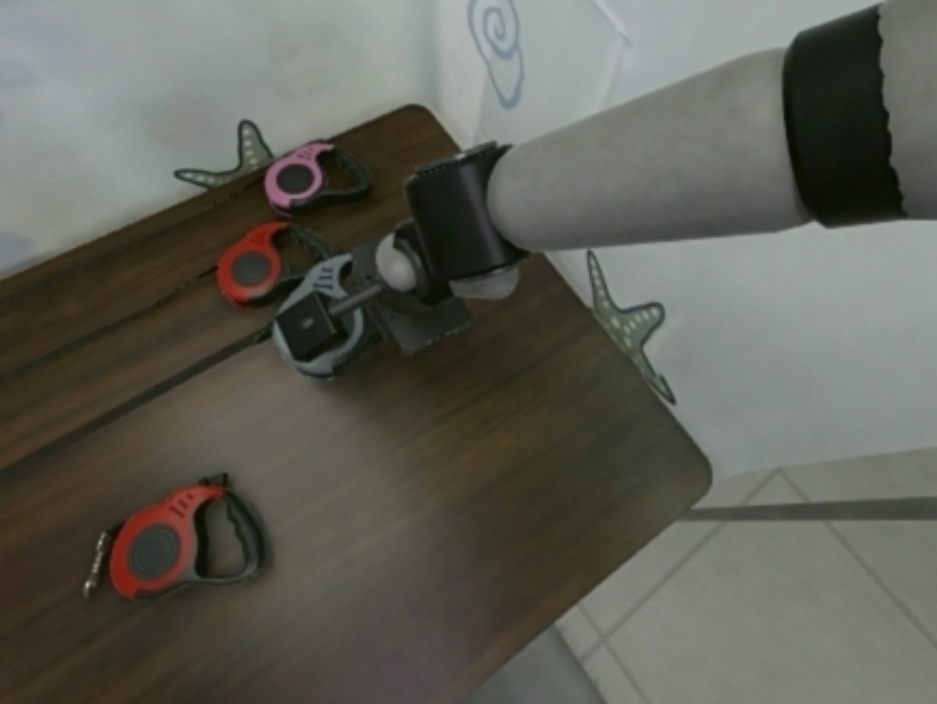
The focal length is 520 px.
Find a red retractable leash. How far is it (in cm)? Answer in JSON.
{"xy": [175, 551], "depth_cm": 45.2}
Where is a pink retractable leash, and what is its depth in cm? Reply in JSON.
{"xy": [299, 191], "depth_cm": 61.9}
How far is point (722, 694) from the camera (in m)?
1.076
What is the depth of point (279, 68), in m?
0.575
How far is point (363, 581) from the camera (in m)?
0.481
